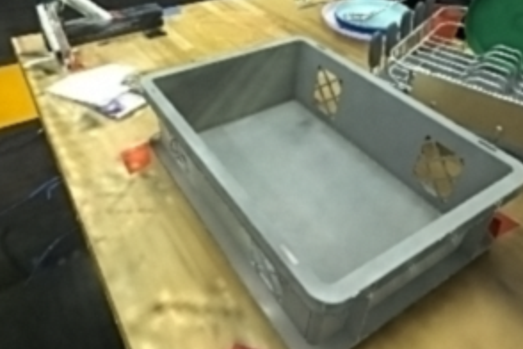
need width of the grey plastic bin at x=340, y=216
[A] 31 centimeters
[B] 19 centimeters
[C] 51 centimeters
[A]
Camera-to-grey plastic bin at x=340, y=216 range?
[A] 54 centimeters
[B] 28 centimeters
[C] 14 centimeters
[A]
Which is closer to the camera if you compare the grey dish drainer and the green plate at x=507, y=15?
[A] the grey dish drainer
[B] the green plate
[A]
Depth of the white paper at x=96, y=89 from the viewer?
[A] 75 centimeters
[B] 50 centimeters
[A]
